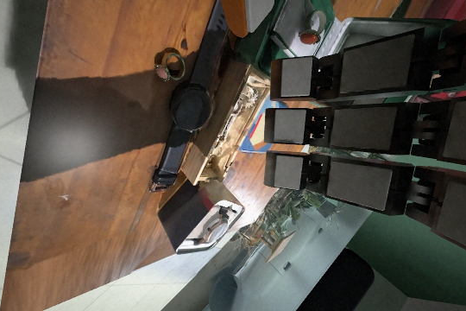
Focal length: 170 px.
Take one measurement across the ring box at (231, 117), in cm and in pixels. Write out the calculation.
Actual size ≈ 14.8 cm
Endpoints: (204, 180), (253, 67)
Size in the image = sqrt((253 - 204)^2 + (180 - 67)^2) = 123 px
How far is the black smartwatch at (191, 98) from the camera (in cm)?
18.4
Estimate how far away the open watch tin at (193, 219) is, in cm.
22.7
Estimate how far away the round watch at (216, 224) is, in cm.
23.3
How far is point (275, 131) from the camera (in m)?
0.134
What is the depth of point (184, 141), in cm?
20.1
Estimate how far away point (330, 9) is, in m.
0.193
